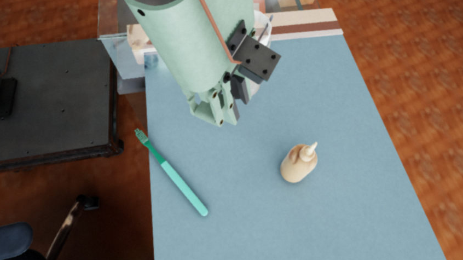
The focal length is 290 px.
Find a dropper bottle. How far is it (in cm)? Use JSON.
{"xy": [295, 174], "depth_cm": 40.4}
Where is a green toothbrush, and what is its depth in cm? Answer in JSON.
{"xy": [184, 189], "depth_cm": 42.6}
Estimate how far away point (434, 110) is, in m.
1.734
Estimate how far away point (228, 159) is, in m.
0.458
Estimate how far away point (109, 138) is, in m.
1.162
